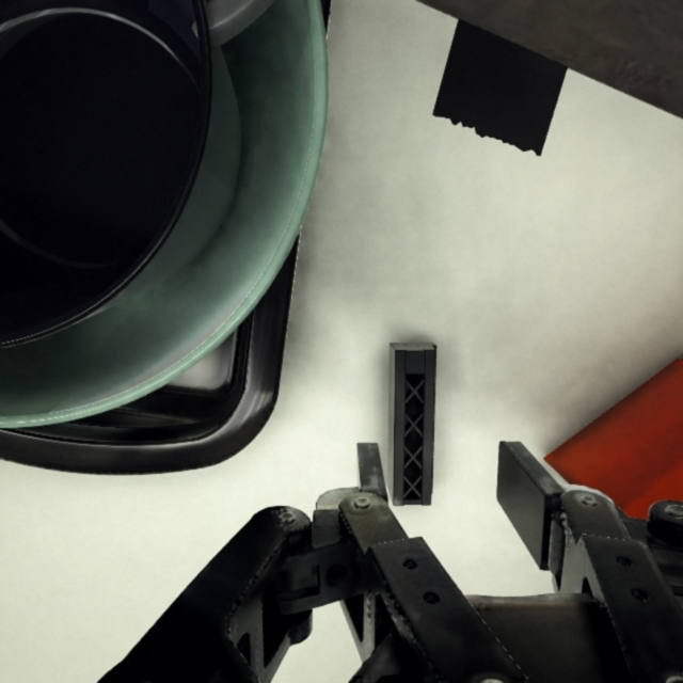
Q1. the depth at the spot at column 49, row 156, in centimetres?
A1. 18 centimetres

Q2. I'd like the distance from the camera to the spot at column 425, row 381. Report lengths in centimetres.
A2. 20 centimetres

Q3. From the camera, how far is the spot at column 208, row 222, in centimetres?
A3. 14 centimetres

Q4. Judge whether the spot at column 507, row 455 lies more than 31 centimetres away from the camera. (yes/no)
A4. no

